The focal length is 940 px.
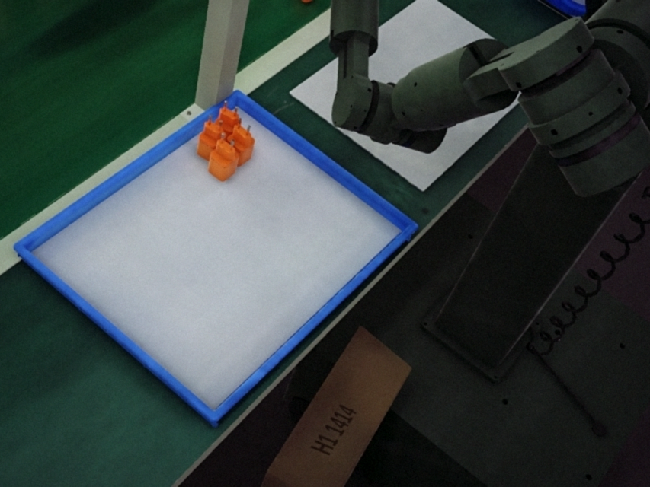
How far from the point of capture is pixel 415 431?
5.542ft

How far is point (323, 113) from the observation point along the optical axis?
4.924 ft

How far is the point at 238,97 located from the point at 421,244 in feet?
2.07

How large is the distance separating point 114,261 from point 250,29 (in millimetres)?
541

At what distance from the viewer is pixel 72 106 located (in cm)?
141.0

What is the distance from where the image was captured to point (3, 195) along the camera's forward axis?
1290 millimetres

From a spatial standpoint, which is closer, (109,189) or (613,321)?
(109,189)

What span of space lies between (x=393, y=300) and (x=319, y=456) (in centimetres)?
47.8

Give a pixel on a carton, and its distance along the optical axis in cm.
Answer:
(358, 398), 150.7 cm

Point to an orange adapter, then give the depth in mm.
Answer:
(227, 154), 1331 mm

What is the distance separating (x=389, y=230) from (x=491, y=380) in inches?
20.79

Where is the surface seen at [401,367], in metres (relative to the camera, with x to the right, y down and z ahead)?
(0.127, 0.205, 1.557)

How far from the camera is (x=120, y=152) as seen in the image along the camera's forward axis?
1378 mm

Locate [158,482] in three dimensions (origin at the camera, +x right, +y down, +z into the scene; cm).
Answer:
(-19.3, 27.8, 109.4)

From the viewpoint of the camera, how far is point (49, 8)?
1524 millimetres

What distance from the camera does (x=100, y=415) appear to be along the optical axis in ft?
3.70

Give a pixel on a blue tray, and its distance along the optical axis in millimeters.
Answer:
(133,173), 1329 millimeters

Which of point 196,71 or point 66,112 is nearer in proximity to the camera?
point 66,112

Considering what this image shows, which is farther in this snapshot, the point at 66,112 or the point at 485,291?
the point at 485,291

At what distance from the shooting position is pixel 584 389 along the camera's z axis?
5.934 ft
